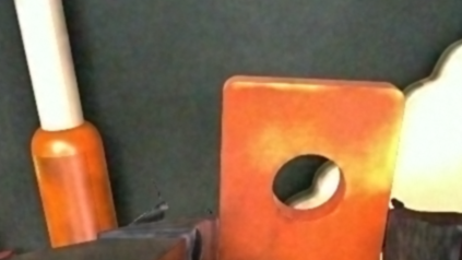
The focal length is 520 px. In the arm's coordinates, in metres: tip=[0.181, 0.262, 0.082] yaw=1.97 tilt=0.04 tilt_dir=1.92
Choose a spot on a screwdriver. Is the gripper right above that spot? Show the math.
Screwdriver: pixel (82, 215)
Going straight down, the gripper lands at: (265, 120)
Offset right in the picture ≈ -0.053 m
Offset up in the picture ≈ -0.021 m
Picture right, in the arm's axes = (cos(yaw), sin(yaw)) = (cos(1.97), sin(1.97)) = (-0.389, 0.921)
Picture up, in the arm's axes = (-sin(yaw), cos(yaw)) = (-0.921, -0.389)
Move = offset right × picture right + offset up × picture up = -0.053 × (-0.389, 0.921) + (-0.021) × (-0.921, -0.389) = (0.040, -0.041) m
Target = tip + move = (0.181, 0.262) + (0.040, -0.041) = (0.221, 0.221) m
Length of the move = √(0.040² + (-0.041)²) = 0.057 m
Lined up (within 0.02 m)? 0.057 ≥ 0.02, so no
